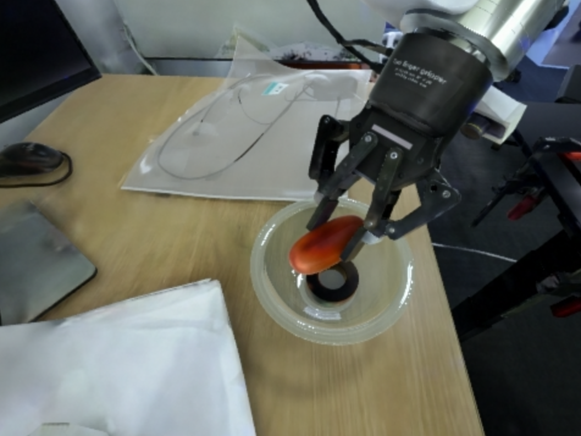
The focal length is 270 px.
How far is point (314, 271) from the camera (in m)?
0.251
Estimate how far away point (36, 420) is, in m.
0.224
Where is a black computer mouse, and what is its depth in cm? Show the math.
Location: (11, 161)
Opposite edges: (23, 141), (23, 176)
Apparent span = 176 - 141 = 35 px
Physical span ~ 5.7 cm
Depth = focal length * physical span / apparent span = 270 * 5.7 / 35 = 44.0 cm
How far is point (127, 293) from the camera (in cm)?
34.5
